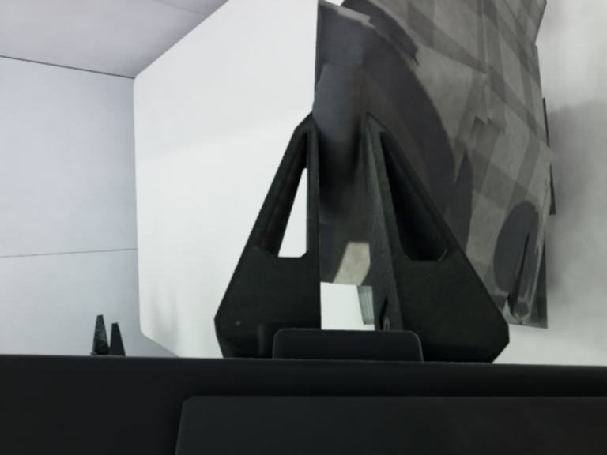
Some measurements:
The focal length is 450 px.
Along the camera's viewing axis, point (478, 157) is 7.1 inches out.
The range from the camera to point (439, 167) is 6.5 inches.
For point (137, 186) versus point (261, 66), the deeper object is point (137, 186).
Along the camera's viewing axis, point (489, 58) is 7.4 inches out.
Depth-wise, of point (171, 110) and point (518, 169), the nearer is point (518, 169).
The distance of point (478, 157) from point (489, 58) is about 1.7 inches.
